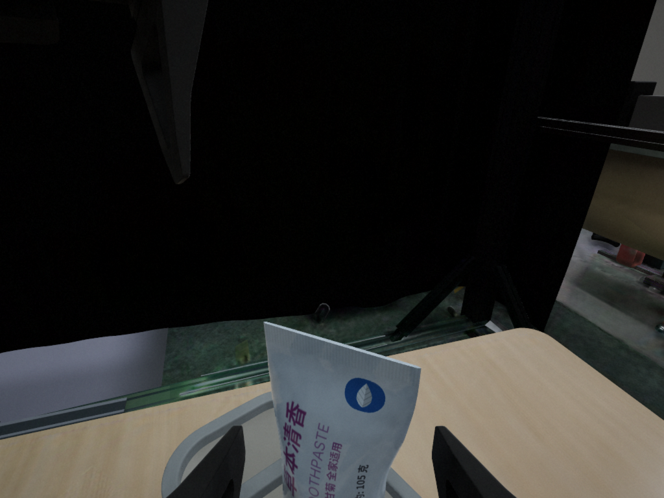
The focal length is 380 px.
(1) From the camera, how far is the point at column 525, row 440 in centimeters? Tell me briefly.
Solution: I'd say 29.8 cm.
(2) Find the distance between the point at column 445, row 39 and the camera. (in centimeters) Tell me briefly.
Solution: It's roughly 120.0 cm from the lens.
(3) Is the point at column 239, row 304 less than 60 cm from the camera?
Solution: no
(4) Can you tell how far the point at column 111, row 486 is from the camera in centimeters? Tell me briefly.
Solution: Looks like 26.1 cm.
